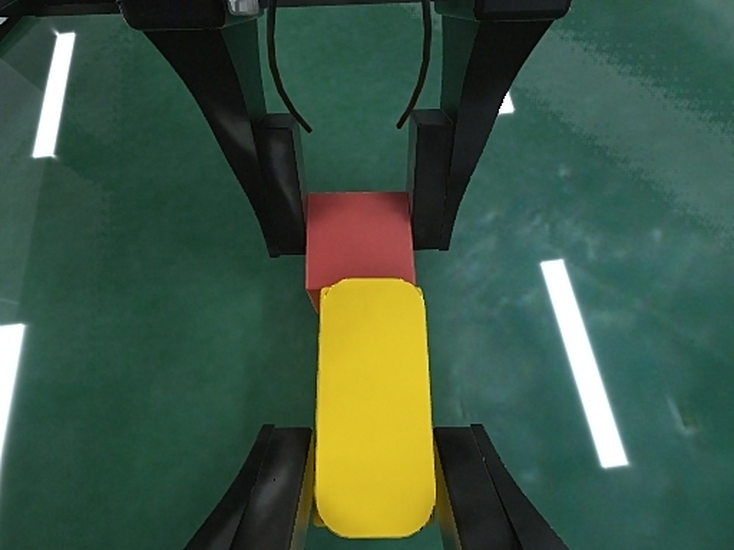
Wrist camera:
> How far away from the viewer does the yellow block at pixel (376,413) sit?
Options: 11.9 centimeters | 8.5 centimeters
8.5 centimeters
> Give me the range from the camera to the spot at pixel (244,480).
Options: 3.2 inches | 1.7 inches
3.2 inches
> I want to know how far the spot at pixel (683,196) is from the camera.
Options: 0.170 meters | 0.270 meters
0.170 meters
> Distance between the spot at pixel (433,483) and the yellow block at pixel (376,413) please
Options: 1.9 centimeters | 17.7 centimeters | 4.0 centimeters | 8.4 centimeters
1.9 centimeters
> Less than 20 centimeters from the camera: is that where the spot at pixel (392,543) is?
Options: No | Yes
Yes
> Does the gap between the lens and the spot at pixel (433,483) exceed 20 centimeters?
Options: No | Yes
No
